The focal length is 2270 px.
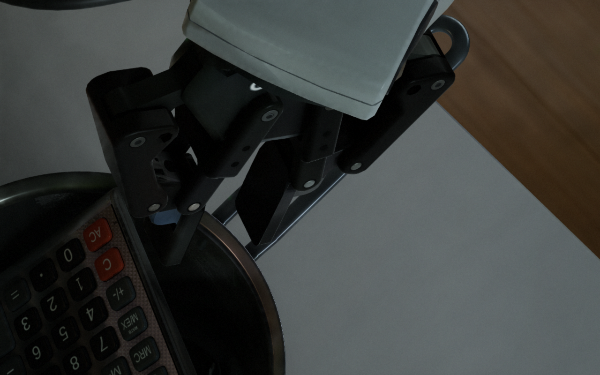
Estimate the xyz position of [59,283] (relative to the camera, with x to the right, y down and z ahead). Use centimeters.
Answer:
(-10.2, 4.1, 96.8)

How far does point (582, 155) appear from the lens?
6.258ft

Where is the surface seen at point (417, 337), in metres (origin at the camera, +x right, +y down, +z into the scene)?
(0.054, 0.069, 1.046)

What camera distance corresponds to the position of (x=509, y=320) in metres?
1.050

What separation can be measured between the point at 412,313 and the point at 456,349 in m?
0.027

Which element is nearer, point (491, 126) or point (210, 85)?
point (210, 85)

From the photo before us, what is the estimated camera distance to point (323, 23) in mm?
662

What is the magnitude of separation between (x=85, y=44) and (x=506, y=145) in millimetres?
845

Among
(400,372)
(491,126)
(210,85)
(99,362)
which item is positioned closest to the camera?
(210,85)

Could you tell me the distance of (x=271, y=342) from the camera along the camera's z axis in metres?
0.933

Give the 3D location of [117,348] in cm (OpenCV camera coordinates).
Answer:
(-7.6, 6.7, 94.6)

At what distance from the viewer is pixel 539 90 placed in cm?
193.5

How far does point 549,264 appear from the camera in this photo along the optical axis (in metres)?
1.062

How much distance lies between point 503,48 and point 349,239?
909mm

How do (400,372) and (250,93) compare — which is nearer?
(250,93)

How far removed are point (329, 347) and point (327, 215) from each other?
0.219 ft

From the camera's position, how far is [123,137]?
2.477 ft

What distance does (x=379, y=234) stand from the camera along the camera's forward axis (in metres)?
1.069

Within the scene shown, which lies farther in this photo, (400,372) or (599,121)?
(599,121)

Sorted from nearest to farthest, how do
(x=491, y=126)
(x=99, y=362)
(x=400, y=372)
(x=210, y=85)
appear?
(x=210, y=85) → (x=99, y=362) → (x=400, y=372) → (x=491, y=126)

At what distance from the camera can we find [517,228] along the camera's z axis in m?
1.070

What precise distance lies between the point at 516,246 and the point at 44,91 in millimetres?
241

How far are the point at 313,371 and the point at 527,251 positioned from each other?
117 mm
